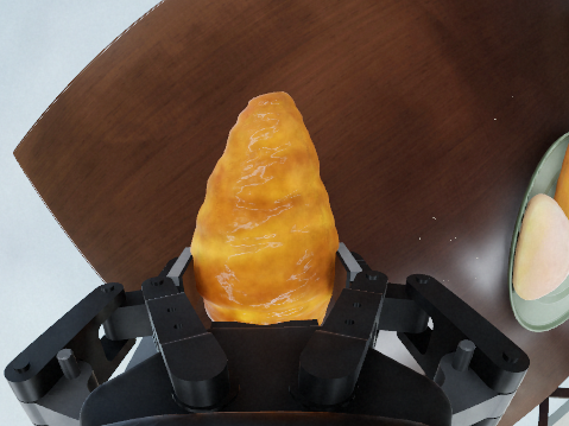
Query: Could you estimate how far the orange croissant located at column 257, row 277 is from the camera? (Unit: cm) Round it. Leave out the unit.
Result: 12
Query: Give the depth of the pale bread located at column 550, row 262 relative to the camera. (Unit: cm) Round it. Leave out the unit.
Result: 23
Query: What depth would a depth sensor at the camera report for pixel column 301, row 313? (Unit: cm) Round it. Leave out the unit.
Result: 13
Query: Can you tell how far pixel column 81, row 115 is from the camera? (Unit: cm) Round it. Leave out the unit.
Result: 23
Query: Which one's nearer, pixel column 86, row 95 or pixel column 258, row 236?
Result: pixel column 258, row 236
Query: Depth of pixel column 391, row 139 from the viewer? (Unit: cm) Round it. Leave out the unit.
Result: 25
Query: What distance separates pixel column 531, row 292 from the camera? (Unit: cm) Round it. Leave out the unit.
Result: 25
